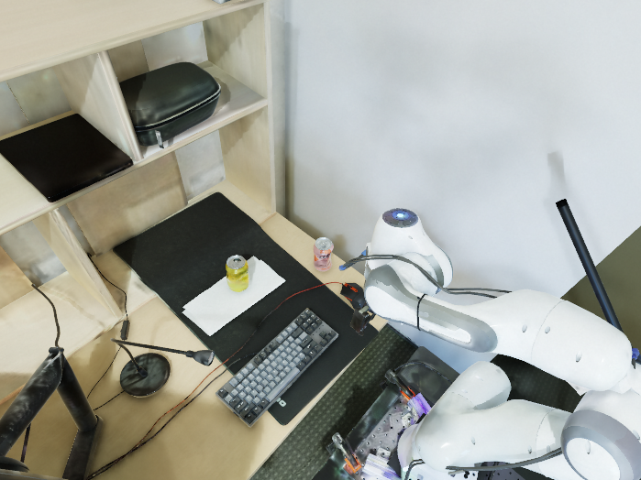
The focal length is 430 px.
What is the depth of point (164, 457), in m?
1.052
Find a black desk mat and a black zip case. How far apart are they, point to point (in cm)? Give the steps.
Black desk mat: pixel (198, 252), depth ≈ 139.0 cm
Black zip case: pixel (193, 99), depth ≈ 99.5 cm
Difference across the image ≈ 38.4 cm
Depth difference = 139.0 - 99.5 = 39.5 cm
Distance = sqrt(difference across the image^2 + depth difference^2) = sqrt(38.4^2 + 39.5^2) = 55.1 cm
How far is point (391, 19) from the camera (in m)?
1.229
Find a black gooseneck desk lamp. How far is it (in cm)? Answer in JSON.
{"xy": [141, 379], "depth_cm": 113.1}
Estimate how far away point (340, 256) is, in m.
2.136
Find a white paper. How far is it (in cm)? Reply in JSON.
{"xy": [230, 303], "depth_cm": 132.3}
